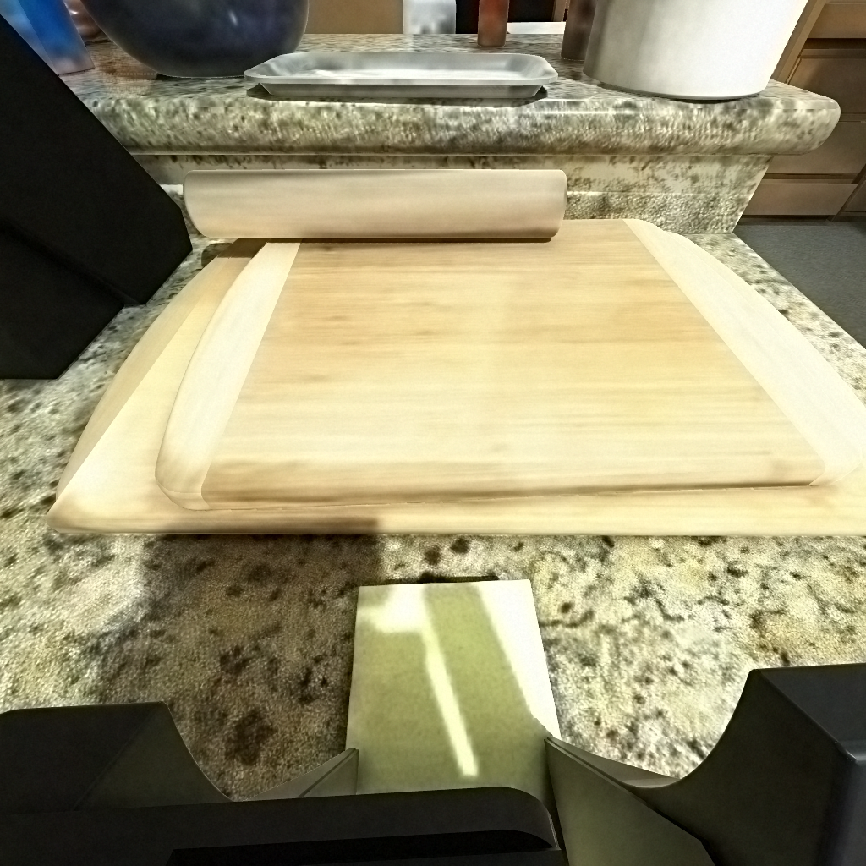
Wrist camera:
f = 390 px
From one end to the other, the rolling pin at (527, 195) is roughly 11.3 inches.
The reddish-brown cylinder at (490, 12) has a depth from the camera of 19.6 inches.
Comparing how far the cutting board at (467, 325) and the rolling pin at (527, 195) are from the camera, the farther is the rolling pin.
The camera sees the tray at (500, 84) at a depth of 11.7 inches.
